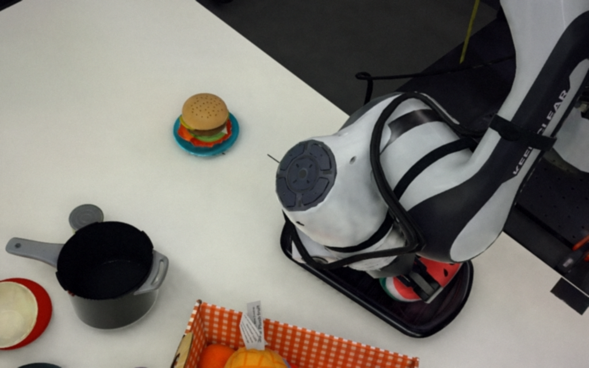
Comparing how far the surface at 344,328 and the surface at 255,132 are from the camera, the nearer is the surface at 344,328.
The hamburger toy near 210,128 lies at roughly 109.3 cm from the camera.
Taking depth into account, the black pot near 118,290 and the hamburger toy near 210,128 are 26.8 cm apart.
